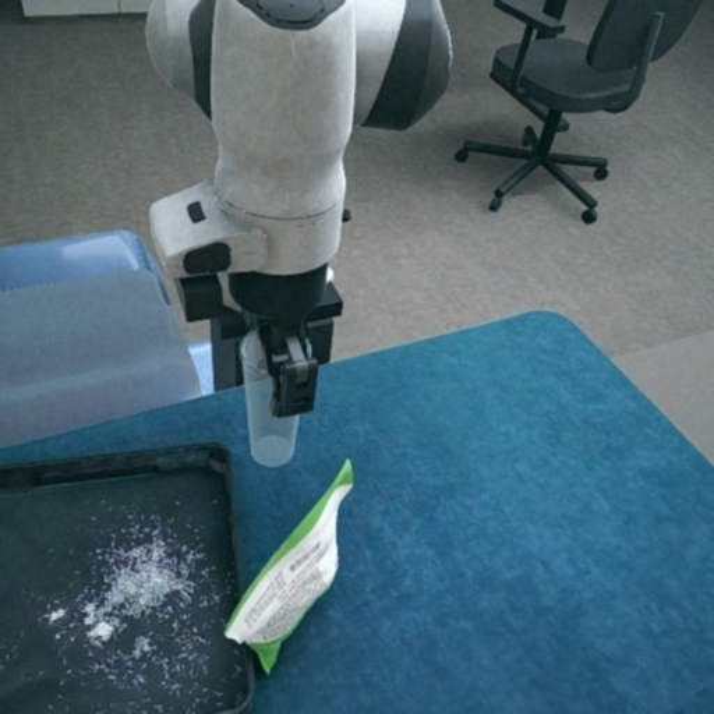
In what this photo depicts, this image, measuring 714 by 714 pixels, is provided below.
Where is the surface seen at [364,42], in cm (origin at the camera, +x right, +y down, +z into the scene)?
(0.5, -20.9, 45.9)

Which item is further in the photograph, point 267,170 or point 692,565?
point 692,565

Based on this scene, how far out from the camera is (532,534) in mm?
742

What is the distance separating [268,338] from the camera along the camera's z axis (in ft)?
1.769

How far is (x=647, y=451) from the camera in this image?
33.20 inches

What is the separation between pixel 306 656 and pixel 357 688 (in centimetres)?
5.4

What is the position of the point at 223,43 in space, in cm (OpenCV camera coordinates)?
(-7.3, -17.2, 38.0)

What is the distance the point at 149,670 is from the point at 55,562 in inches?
5.71

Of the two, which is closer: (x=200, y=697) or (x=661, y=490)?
(x=200, y=697)

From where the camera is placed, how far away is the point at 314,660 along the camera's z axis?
24.60 inches

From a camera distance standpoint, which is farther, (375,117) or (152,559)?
(152,559)

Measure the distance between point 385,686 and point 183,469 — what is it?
0.996 ft

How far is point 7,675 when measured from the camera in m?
0.584

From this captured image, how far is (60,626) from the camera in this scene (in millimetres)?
618

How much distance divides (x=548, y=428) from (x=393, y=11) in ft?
1.793

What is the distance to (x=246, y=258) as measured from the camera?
0.458 metres

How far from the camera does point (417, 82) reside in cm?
47.4
